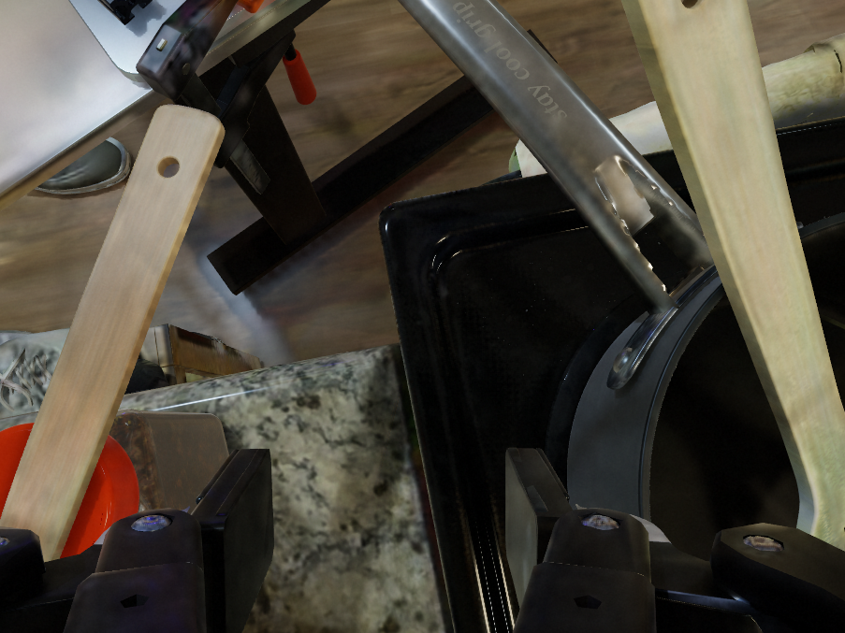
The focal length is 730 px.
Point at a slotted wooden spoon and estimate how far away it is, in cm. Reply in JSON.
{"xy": [724, 133], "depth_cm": 18.0}
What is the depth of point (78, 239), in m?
1.284
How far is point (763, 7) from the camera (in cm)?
134.3
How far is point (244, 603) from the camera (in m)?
0.116
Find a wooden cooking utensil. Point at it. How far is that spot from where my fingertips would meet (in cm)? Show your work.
Where the fingertips would meet: pixel (388, 496), depth ≈ 14.3 cm
Wooden cooking utensil: pixel (109, 366), depth ≈ 23.8 cm
Forward = object depth − fingertip depth = 23.8 − 14.3 = 9.5 cm
Right of the fingertips ≈ -9.4 cm
Down from the fingertips ≈ -1.6 cm
Straight-line distance = √(forward² + right² + down²) = √(9.5² + (-9.4)² + (-1.6)²) = 13.5 cm
